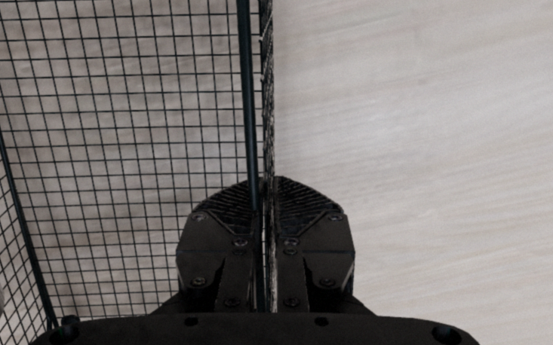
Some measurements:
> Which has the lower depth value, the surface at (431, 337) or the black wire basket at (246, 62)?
the surface at (431, 337)
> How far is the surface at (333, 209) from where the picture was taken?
16.6 cm
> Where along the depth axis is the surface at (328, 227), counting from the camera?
14.7 cm
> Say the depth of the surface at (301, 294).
11.0 cm
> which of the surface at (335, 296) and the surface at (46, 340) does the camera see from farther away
the surface at (335, 296)
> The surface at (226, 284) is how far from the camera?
11.4 cm
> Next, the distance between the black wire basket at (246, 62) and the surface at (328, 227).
6.3 cm
